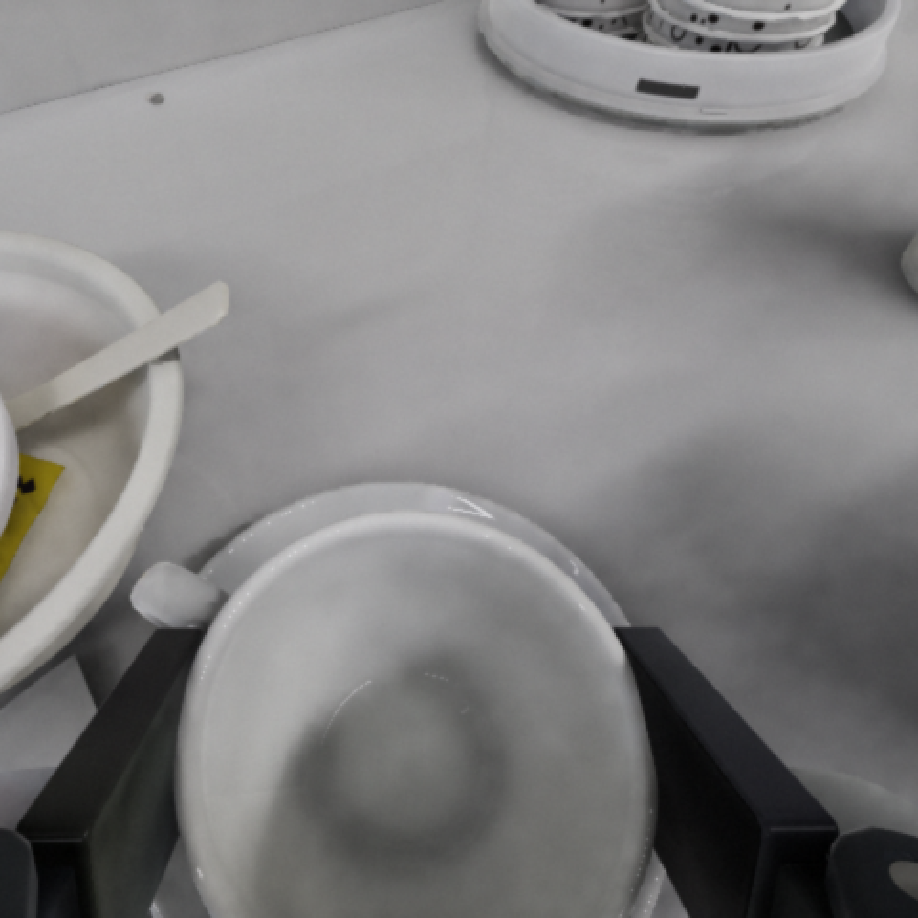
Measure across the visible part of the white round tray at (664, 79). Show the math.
True size ≈ 20.2 cm
Edge pixels: (504, 65), (885, 65)
Size in the image = 885 - 504 = 381 px
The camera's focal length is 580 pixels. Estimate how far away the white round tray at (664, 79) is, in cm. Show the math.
Depth = focal length · true size / size in the image = 580 · 20.2 / 381 = 30.8 cm
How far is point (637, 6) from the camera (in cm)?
32.0
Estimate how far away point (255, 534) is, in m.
0.155
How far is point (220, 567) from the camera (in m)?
0.151
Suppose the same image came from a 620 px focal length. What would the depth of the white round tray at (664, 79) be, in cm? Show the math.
Depth = focal length · true size / size in the image = 620 · 20.2 / 381 = 32.9 cm
